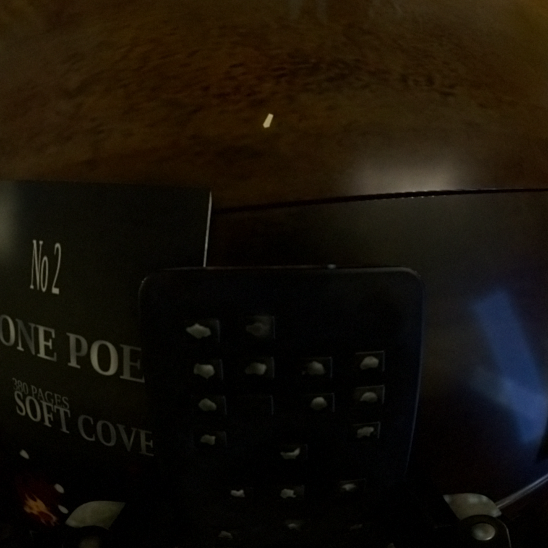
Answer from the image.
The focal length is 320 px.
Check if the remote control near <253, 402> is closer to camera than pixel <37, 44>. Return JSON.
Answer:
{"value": true}
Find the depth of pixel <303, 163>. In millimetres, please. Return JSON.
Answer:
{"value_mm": 141}
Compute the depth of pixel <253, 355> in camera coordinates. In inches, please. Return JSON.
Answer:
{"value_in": 2.3}
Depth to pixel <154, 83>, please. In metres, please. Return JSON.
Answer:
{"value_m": 0.144}
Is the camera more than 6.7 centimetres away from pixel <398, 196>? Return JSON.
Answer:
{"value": true}
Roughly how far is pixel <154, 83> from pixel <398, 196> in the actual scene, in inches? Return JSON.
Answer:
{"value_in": 5.6}
